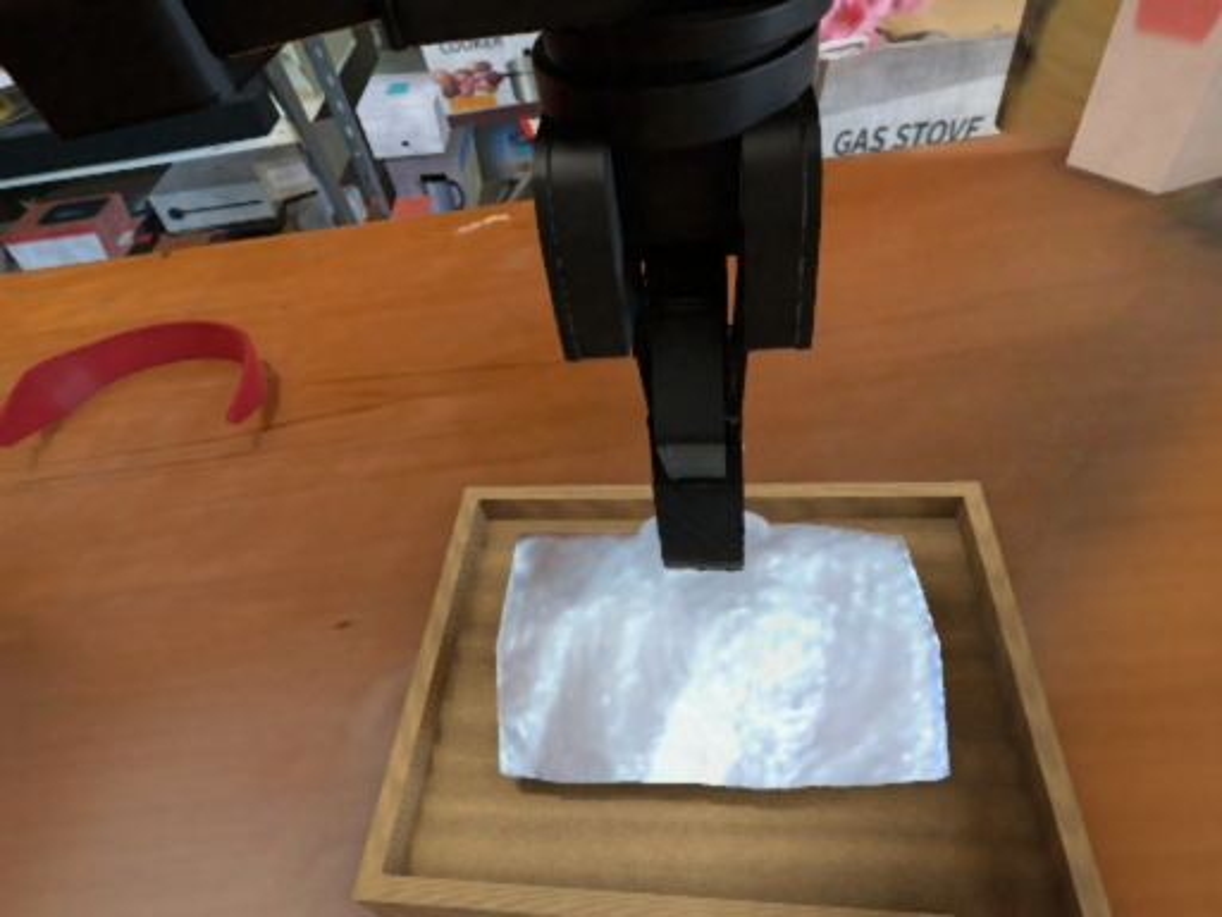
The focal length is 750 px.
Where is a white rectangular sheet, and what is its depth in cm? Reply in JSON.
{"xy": [829, 626], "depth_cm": 25.0}
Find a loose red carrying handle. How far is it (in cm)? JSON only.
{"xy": [51, 402], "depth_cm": 47.7}
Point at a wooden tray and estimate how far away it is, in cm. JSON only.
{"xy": [1051, 813], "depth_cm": 24.6}
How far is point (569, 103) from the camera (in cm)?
13.7
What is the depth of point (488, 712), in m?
0.31
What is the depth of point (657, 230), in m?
0.15
